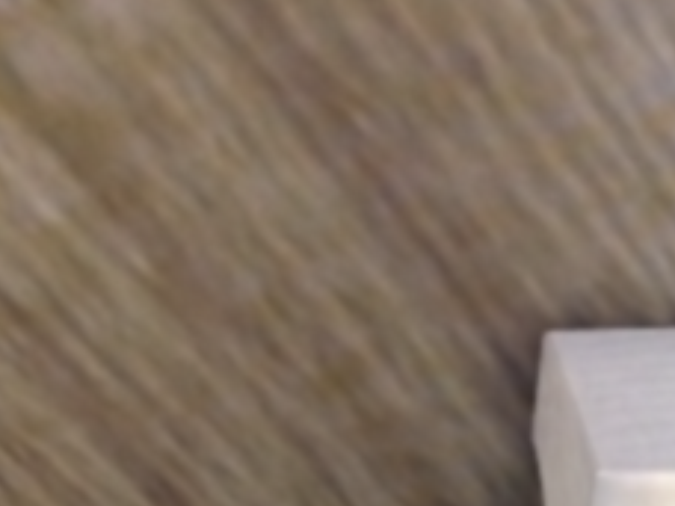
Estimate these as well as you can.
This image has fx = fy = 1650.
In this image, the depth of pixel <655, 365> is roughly 195 mm.
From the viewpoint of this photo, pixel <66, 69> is 181 mm away.
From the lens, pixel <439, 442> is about 210 mm away.
